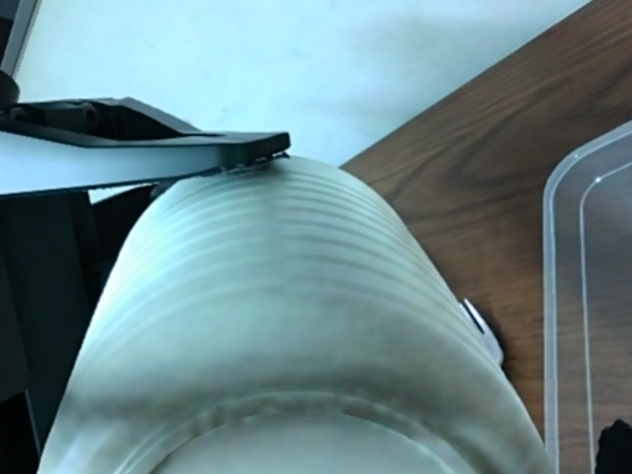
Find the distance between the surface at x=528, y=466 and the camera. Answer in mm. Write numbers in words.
Sixty-one millimetres.
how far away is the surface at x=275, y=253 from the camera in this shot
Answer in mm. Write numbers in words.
Seventy millimetres.
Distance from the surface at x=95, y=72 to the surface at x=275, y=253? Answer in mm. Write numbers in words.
Six hundred twenty-five millimetres.
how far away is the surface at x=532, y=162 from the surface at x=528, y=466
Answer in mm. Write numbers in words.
Three hundred ninety-six millimetres.
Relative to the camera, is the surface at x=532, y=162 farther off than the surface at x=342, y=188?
Yes.
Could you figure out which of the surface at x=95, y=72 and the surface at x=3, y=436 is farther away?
The surface at x=95, y=72.
